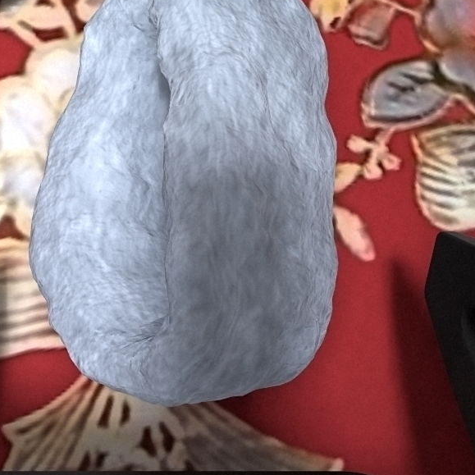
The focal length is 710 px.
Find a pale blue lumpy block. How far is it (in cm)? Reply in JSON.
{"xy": [177, 166], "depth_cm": 11.5}
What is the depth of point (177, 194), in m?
0.115
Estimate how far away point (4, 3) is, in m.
0.170
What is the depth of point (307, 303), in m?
0.123
